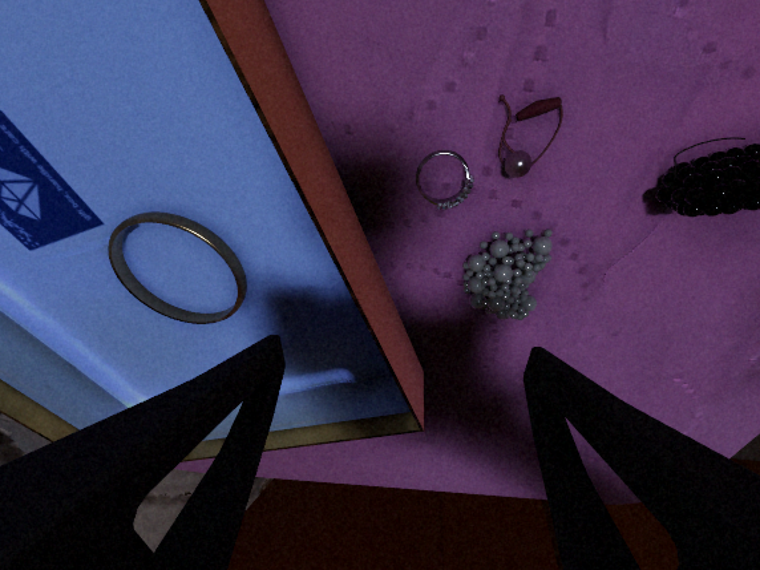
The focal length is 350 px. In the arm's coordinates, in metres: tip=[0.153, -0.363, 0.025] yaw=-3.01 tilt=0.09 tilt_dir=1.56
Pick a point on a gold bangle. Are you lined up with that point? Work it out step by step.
Gold bangle: pixel (194, 230)
Going straight down, the gripper lands at: (408, 246)
Offset right in the image ≈ -0.097 m
Offset up in the image ≈ 0.010 m
Image right, in the arm's axes = (cos(yaw), sin(yaw)) = (cos(-3.01), sin(-3.01)) = (-0.991, -0.131)
Image up, in the arm's axes = (-sin(yaw), cos(yaw)) = (0.131, -0.991)
Move = offset right × image right + offset up × image up = -0.097 × (-0.991, -0.131) + 0.010 × (0.131, -0.991) = (0.097, 0.003) m
Target = tip + move = (0.153, -0.363) + (0.097, 0.003) = (0.250, -0.360) m
Distance to move = √(0.097² + 0.003²) = 0.097 m
Lined up (within 0.02 m)? 0.097 ≥ 0.02, so no
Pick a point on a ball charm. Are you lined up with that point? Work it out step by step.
Ball charm: pixel (517, 160)
Going straight down, the gripper lands at: (408, 246)
Offset right in the image ≈ 0.039 m
Offset up in the image ≈ 0.044 m
Image right, in the arm's axes = (cos(yaw), sin(yaw)) = (cos(-3.01), sin(-3.01)) = (-0.991, -0.131)
Image up, in the arm's axes = (-sin(yaw), cos(yaw)) = (0.131, -0.991)
Move = offset right × image right + offset up × image up = 0.039 × (-0.991, -0.131) + 0.044 × (0.131, -0.991) = (-0.033, -0.049) m
Target = tip + move = (0.153, -0.363) + (-0.033, -0.049) = (0.120, -0.412) m
Distance to move = √((-0.033)² + (-0.049)²) = 0.059 m
Lined up (within 0.02 m)? 0.059 ≥ 0.02, so no
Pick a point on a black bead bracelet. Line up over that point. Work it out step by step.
Black bead bracelet: pixel (686, 189)
Going straight down, the gripper lands at: (408, 246)
Offset right in the image ≈ 0.101 m
Offset up in the image ≈ 0.037 m
Image right, in the arm's axes = (cos(yaw), sin(yaw)) = (cos(-3.01), sin(-3.01)) = (-0.991, -0.131)
Image up, in the arm's axes = (-sin(yaw), cos(yaw)) = (0.131, -0.991)
Move = offset right × image right + offset up × image up = 0.101 × (-0.991, -0.131) + 0.037 × (0.131, -0.991) = (-0.095, -0.050) m
Target = tip + move = (0.153, -0.363) + (-0.095, -0.050) = (0.058, -0.413) m
Distance to move = √((-0.095)² + (-0.050)²) = 0.107 m
Lined up to begin with (within 0.02 m)? 0.107 ≥ 0.02, so no
